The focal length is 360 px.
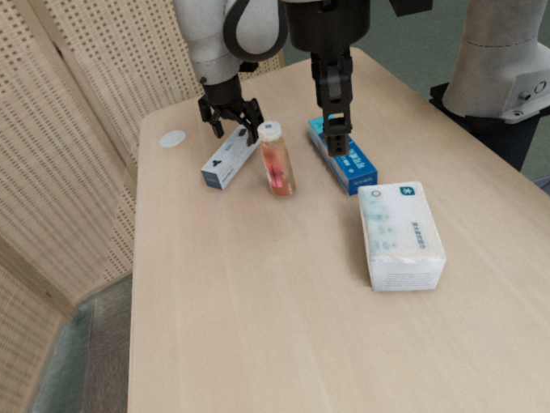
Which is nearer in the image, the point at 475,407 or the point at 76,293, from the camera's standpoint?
the point at 475,407

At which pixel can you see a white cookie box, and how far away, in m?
(240,140), 0.798 m

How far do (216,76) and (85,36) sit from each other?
0.603m

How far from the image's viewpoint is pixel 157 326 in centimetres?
57.3

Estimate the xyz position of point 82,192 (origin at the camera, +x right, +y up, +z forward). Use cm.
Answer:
(-68.5, 5.0, 118.8)

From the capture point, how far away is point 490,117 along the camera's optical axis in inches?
29.71

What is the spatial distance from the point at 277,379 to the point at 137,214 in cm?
45.8

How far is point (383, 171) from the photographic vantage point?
2.389 ft

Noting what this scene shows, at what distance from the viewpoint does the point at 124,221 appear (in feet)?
4.462

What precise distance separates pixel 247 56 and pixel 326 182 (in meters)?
0.296

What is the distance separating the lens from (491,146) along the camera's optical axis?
0.806 metres

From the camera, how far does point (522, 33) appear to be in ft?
2.147

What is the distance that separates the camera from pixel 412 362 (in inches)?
19.41

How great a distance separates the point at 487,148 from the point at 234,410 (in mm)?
625

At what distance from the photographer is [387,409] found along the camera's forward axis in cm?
46.2

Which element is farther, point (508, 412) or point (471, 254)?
point (471, 254)

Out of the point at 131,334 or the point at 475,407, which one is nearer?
the point at 475,407

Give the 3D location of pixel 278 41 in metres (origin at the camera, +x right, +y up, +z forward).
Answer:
(0.003, 0.252, 0.543)

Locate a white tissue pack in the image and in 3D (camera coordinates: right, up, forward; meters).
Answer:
[410,223], at (0.184, -0.021, 0.540)
